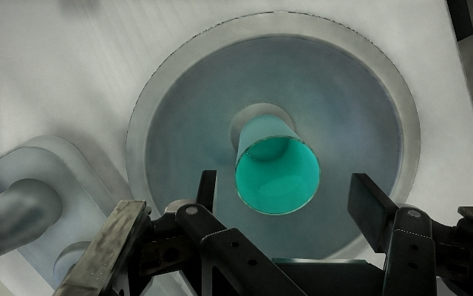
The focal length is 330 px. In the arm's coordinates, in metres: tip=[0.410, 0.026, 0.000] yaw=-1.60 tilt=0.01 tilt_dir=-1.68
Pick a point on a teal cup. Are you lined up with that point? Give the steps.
Teal cup: pixel (281, 186)
Where the gripper would land: (265, 139)
Error right in the image ~ 0.008 m
Error up in the image ~ -0.021 m
Image right, in the arm's axes = (cos(yaw), sin(yaw)) = (cos(-1.60), sin(-1.60)) = (-0.029, -1.000)
Image up, in the arm's axes = (-sin(yaw), cos(yaw)) = (1.000, -0.029)
Move = error right * image right + error up * image up = 0.008 * (-0.029, -1.000) + (-0.021) * (1.000, -0.029) = (-0.021, -0.007) m
Target = tip + move = (0.410, 0.026) + (-0.021, -0.007) = (0.389, 0.019) m
Length of the move = sqrt((-0.021)**2 + (-0.007)**2) = 0.022 m
Lined up (within 0.02 m)? 0.022 >= 0.02, so no
